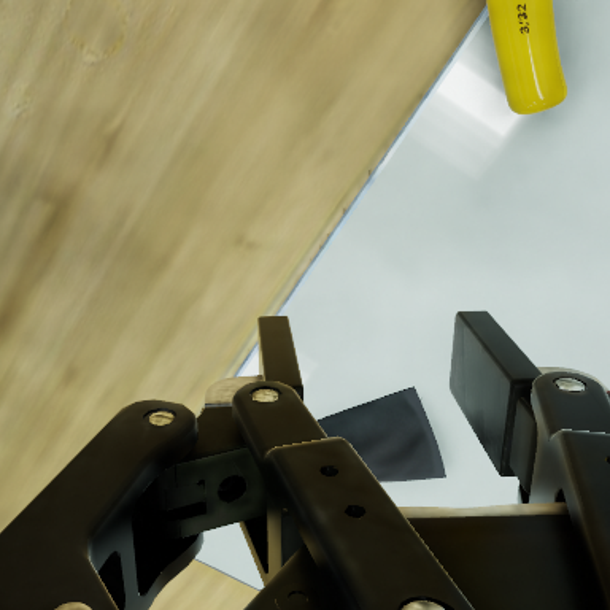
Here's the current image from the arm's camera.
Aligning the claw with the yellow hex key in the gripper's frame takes 3.7 centimeters right and 6.3 centimeters up.
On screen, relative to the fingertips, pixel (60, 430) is lower.
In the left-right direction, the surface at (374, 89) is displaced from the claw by 0.6 centimeters right.
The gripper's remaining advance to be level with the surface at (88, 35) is 5.4 centimeters.
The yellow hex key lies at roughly 17.2 centimeters from the camera.
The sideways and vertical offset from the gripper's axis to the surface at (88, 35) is 7.3 centimeters left and 6.9 centimeters up.
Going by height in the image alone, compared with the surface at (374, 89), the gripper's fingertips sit lower.
